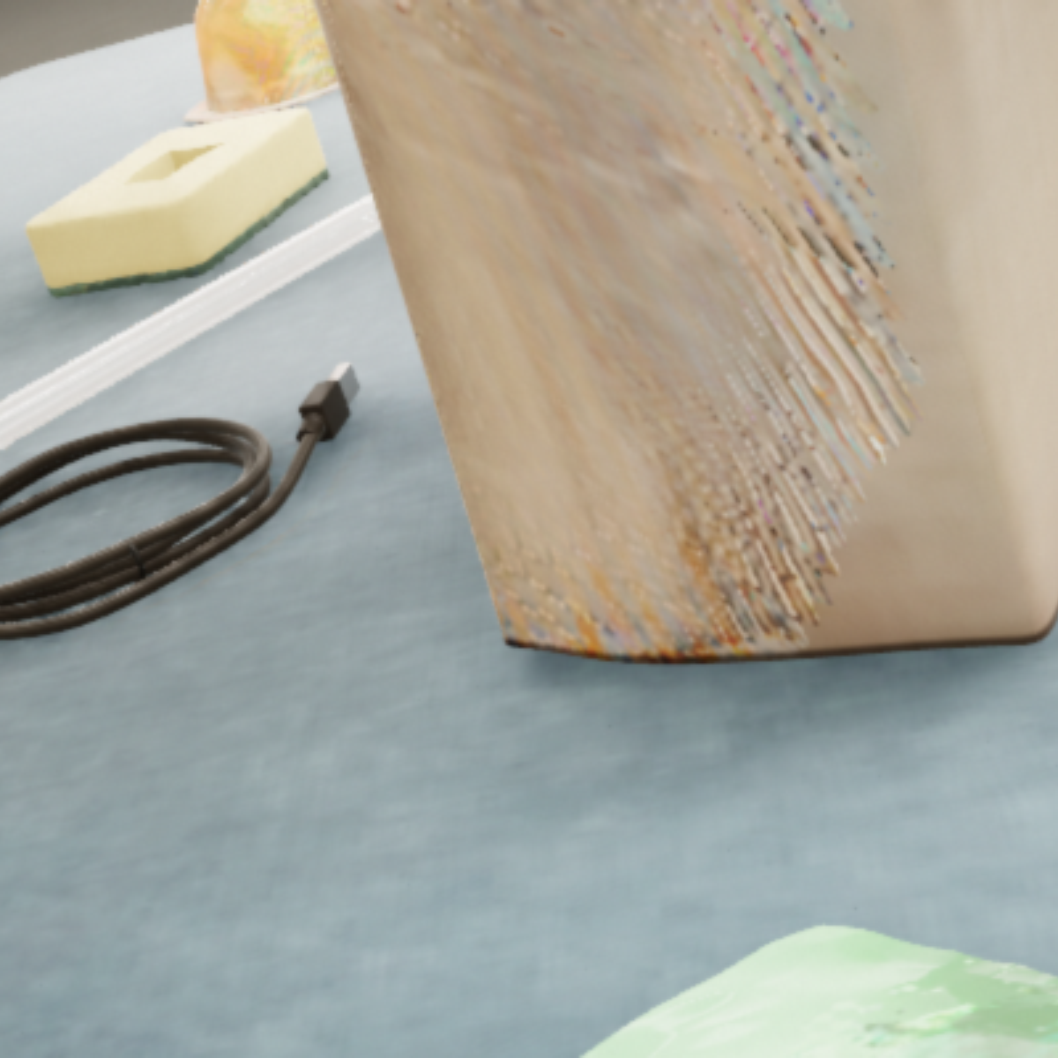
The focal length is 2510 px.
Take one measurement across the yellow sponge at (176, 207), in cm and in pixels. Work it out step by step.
Actual size ≈ 12.4 cm
Edge pixels: (50, 291), (311, 118)
Size in the image = √((311 - 50)² + (291 - 118)²) = 313 px
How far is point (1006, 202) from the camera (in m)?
0.487
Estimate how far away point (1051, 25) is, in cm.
52.4
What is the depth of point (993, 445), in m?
0.477
